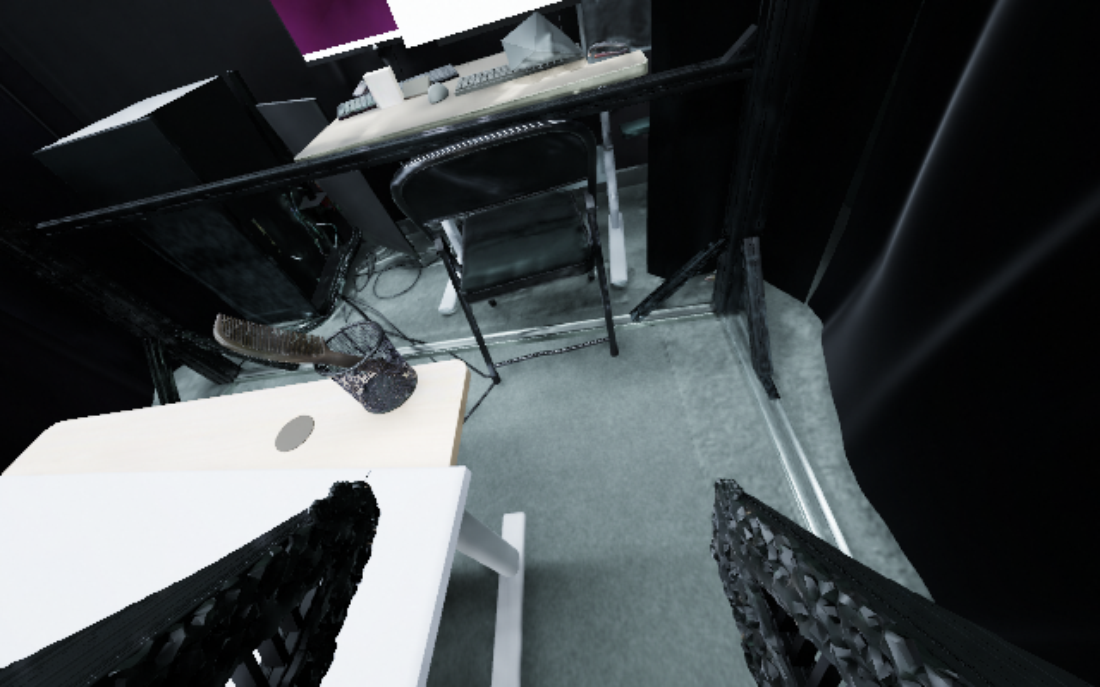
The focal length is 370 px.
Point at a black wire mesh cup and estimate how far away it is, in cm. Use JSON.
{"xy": [377, 394], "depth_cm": 47.2}
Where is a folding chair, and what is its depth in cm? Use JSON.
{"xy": [514, 179], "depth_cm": 79.4}
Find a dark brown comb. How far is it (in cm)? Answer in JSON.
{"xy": [282, 351], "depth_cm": 41.4}
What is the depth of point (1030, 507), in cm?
45.2
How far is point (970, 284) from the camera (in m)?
0.545
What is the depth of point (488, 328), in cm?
147.0
